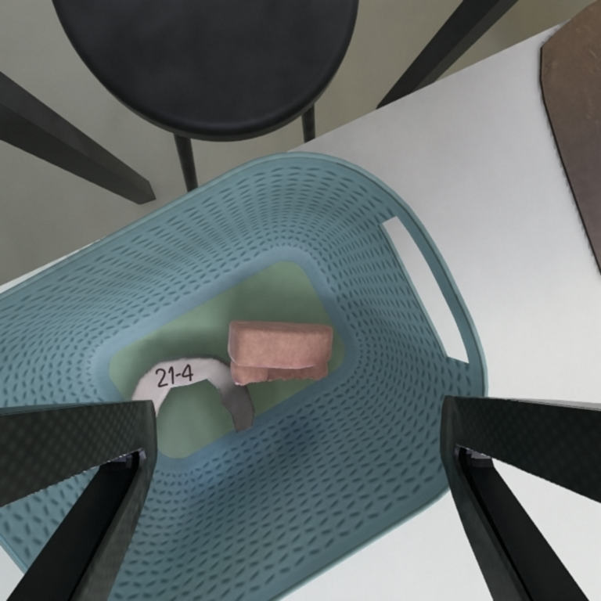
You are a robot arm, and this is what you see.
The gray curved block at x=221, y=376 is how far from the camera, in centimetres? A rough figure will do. 17 centimetres
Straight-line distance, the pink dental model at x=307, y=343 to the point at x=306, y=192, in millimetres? 63 millimetres
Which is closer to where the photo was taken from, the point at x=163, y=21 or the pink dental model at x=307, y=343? the pink dental model at x=307, y=343
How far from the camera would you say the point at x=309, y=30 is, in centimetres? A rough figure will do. 44 centimetres
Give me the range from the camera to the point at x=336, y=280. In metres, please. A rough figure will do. 0.19 metres
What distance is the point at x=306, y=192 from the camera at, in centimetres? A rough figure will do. 13 centimetres
